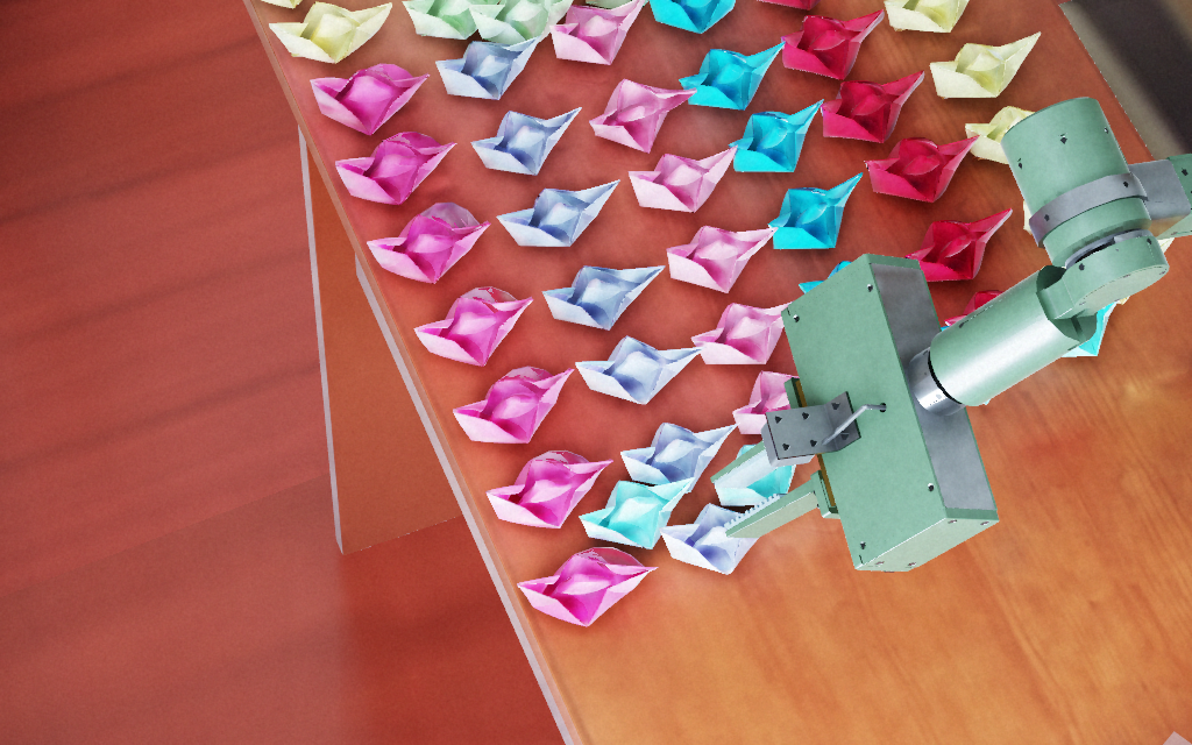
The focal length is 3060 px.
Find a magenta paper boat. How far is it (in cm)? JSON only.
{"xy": [531, 502], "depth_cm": 177.1}
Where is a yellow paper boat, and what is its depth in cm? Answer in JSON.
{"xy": [327, 22], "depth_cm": 193.5}
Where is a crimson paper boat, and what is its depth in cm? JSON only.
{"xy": [814, 49], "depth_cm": 193.9}
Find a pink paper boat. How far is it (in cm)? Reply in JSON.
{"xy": [738, 326], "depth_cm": 182.2}
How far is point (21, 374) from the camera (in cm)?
269.3
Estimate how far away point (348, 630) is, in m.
2.568
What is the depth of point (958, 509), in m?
1.586
